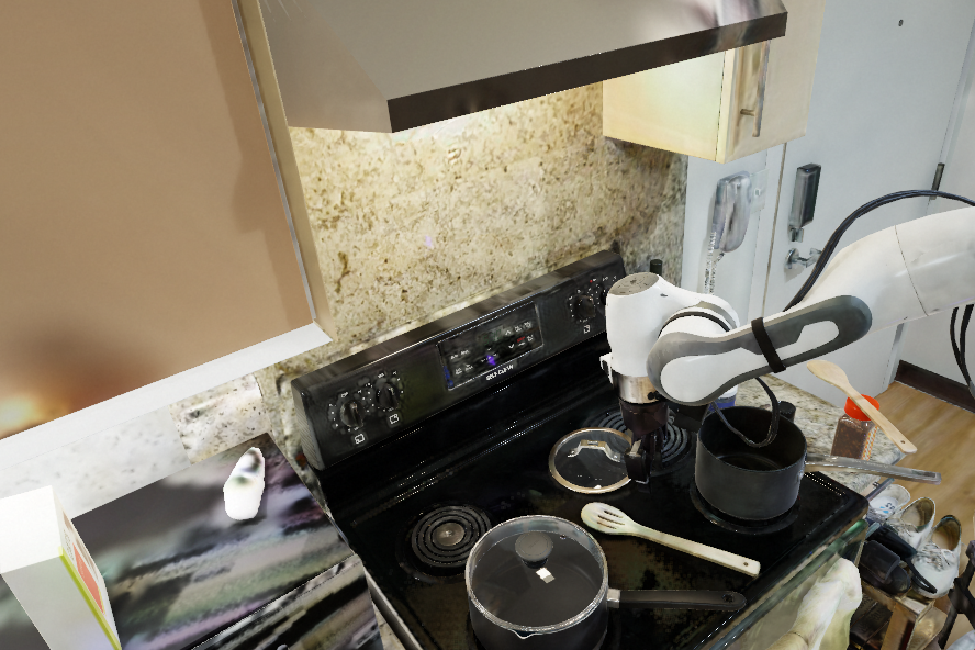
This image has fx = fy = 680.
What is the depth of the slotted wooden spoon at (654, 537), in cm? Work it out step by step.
True span ≈ 29.8 cm
Edges: (581, 509), (756, 576)
Span in the image = √((756 - 581)² + (576 - 509)²) = 187 px
Depth = focal length × true span / span in the image = 680 × 29.8 / 187 = 108.4 cm
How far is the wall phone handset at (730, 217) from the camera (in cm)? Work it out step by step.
True span ≈ 20.0 cm
Edges: (727, 252), (736, 172)
Span in the image = √((736 - 727)² + (252 - 172)²) = 81 px
Depth = focal length × true span / span in the image = 680 × 20.0 / 81 = 167.9 cm
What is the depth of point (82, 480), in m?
1.037
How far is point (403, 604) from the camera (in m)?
1.074
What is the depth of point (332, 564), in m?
0.869
